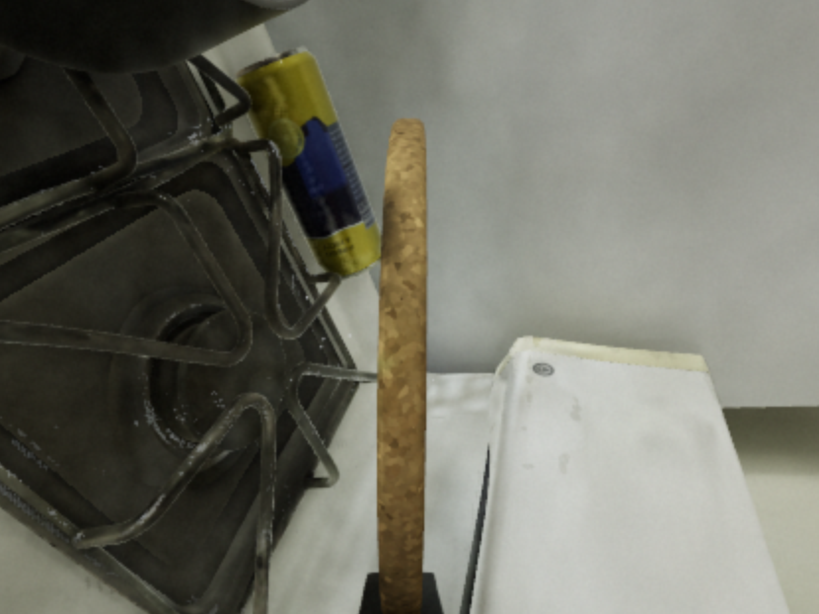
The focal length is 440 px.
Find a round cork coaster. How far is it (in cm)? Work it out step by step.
Location: (399, 490)
Endpoints: (377, 375), (425, 376)
Apparent size = √((425 − 377)² + (376 − 375)²) = 48 px
True size ≈ 1.0 cm
Depth = focal length × true size ÷ apparent size = 440 × 1.0 ÷ 48 = 9.2 cm
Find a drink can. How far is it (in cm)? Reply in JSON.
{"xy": [312, 200], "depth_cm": 30.3}
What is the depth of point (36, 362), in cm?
19.1
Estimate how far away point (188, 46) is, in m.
0.15
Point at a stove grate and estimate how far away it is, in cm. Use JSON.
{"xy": [133, 194], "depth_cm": 20.4}
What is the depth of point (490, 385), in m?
0.43
